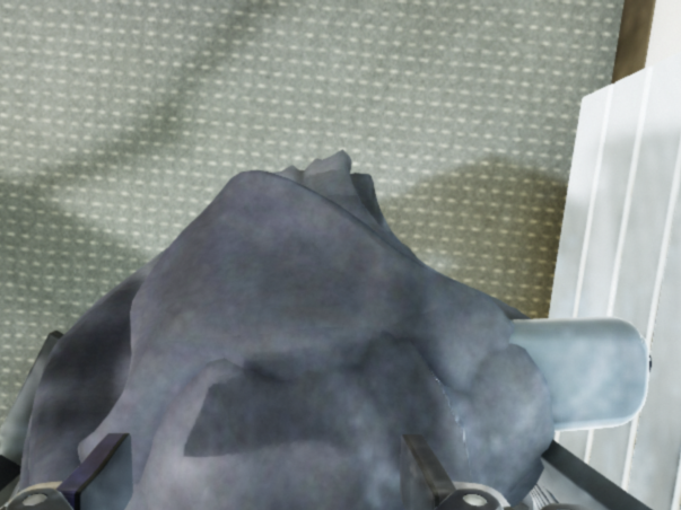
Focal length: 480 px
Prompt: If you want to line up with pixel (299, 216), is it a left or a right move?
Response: Right.

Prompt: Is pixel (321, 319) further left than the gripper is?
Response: No.

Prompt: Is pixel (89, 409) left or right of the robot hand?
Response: Left.

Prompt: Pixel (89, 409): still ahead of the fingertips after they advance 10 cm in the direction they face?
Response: No.

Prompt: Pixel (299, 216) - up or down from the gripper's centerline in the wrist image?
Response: Up.

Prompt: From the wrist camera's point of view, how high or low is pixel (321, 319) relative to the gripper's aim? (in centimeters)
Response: 4 cm up.

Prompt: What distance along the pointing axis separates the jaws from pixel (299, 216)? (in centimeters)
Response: Approx. 8 cm.

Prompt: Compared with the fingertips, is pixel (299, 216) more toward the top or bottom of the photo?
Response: Top.

